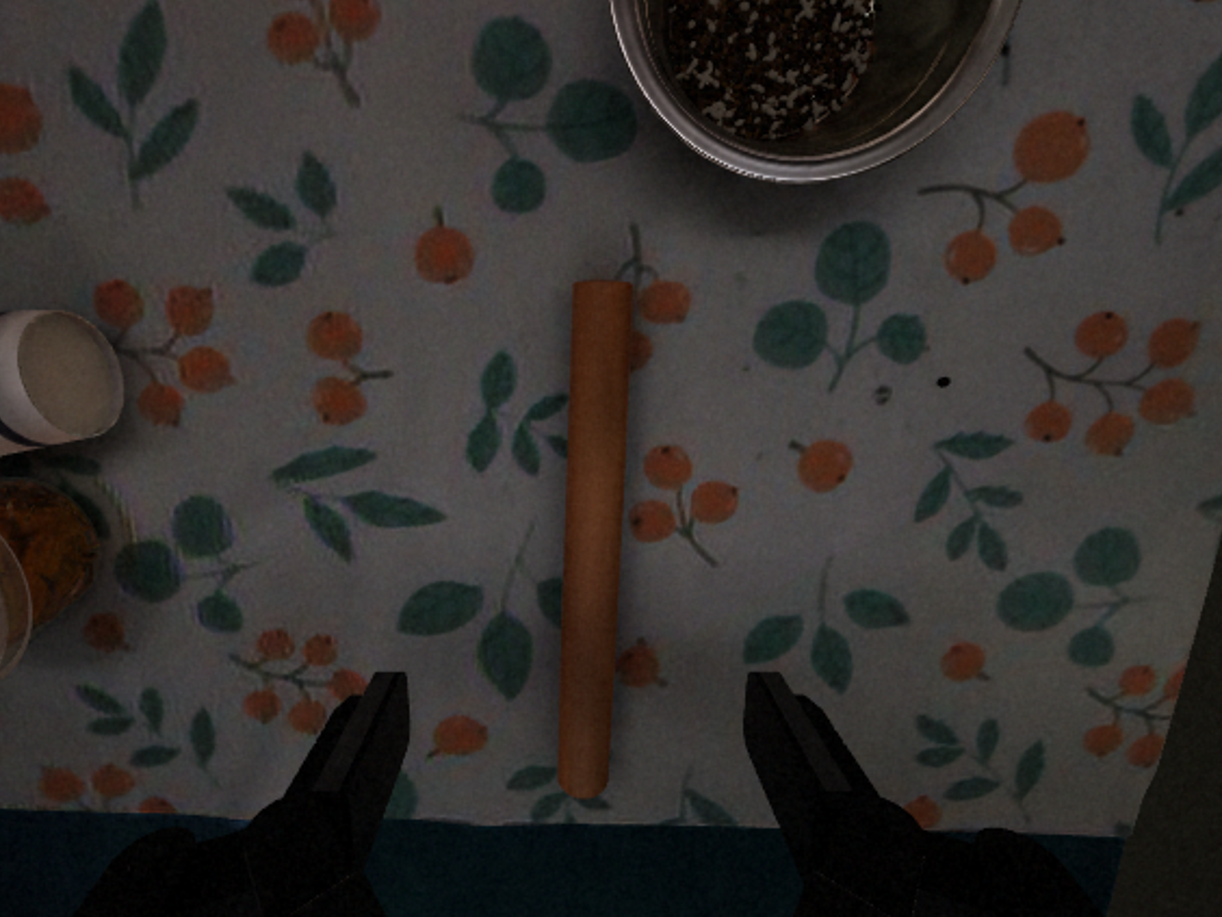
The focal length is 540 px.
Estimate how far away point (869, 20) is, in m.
0.21
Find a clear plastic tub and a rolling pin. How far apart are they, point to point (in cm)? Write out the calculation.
Clear plastic tub: at (29, 517), depth ≈ 22.8 cm
Rolling pin: at (586, 666), depth ≈ 24.5 cm
Difference across the image ≈ 24.6 cm
Depth difference = 24.5 - 22.8 = 1.7 cm
Distance = sqrt(difference across the image^2 + depth difference^2) = sqrt(24.6^2 + 1.7^2) = 24.7 cm
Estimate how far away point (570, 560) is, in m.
0.24
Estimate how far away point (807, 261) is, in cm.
23.4
